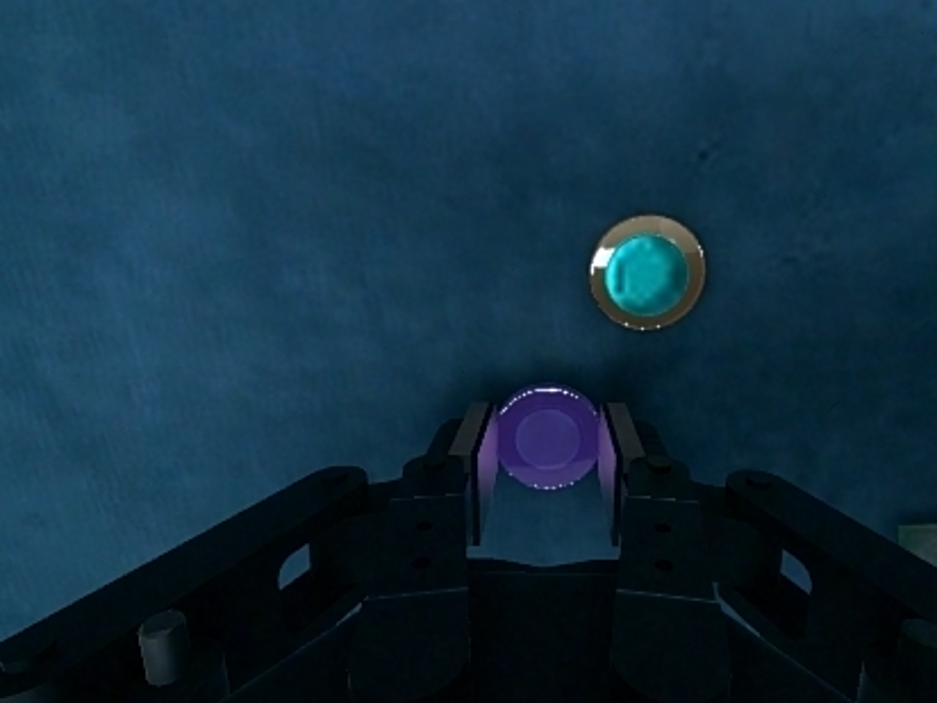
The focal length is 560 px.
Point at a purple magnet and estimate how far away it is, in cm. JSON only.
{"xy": [558, 428], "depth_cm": 15.2}
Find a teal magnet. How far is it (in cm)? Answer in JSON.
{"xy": [656, 280], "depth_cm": 14.0}
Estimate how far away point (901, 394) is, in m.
0.161
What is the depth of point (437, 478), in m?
0.108
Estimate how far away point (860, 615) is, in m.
0.082
